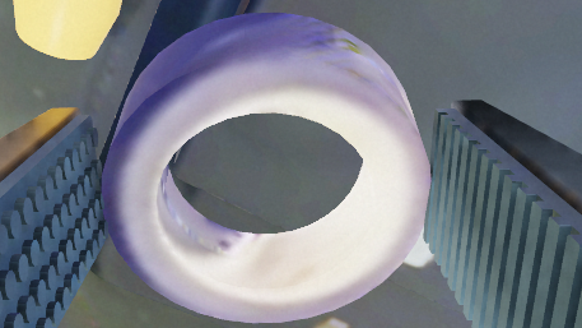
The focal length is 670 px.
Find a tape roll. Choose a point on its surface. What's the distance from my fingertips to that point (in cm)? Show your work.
Where the fingertips would meet: pixel (264, 174), depth ≈ 11.3 cm
Tape roll: pixel (181, 240), depth ≈ 12.2 cm
Forward = object depth - fingertip depth = 12.2 - 11.3 = 0.9 cm
Right of the fingertips ≈ -1.5 cm
Down from the fingertips ≈ 1.1 cm
Straight-line distance = √(forward² + right² + down²) = √(0.9² + (-1.5)² + 1.1²) = 2.1 cm
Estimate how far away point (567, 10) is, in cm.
15.0
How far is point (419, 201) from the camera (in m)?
0.110
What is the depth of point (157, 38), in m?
0.176
